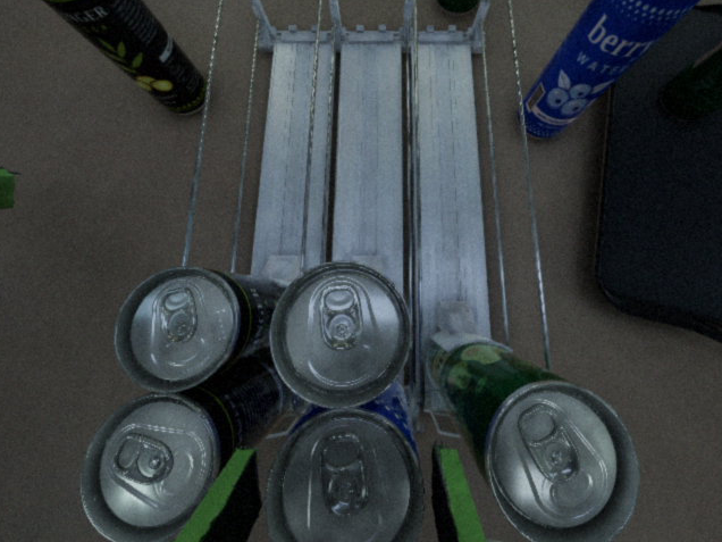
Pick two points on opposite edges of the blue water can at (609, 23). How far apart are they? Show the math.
Physical span ≈ 5.0 cm
Endpoints: (589, 3), (641, 55)
Apparent span = √((641 − 589)² + (55 − 3)²) = 74 px
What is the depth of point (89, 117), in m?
0.27
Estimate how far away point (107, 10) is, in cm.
17.7
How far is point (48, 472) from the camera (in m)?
0.21
